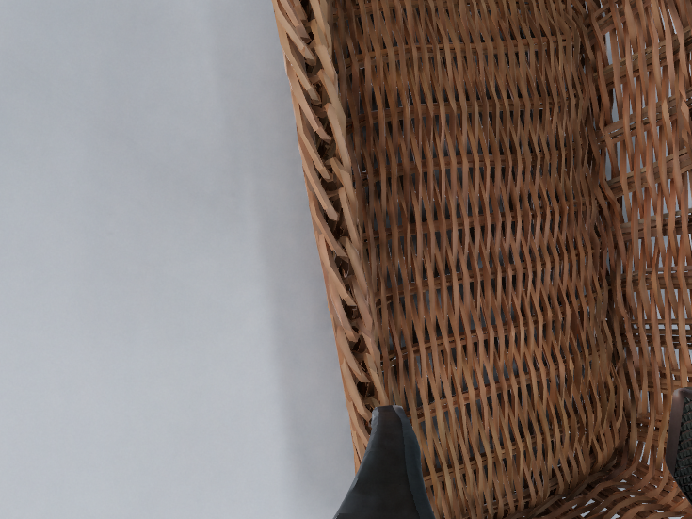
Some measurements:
- Of point x=563, y=383 and the brown wicker basket seen at x=348, y=314, which lies nearer to the camera?
- the brown wicker basket seen at x=348, y=314
- How far away does point x=123, y=26 sit from the point where this was shot? No need to be exact. Don't use digits.
- nineteen centimetres
- How far from point x=123, y=26 is the brown wicker basket seen at x=348, y=314? No need to be exact. Don't use digits.
- fourteen centimetres
- is the camera less than 50 centimetres away from point x=582, y=202
- yes
- Please tell me the depth of point x=122, y=217 as seen from the camera. No need to be exact. Don't use digits.
- nineteen centimetres
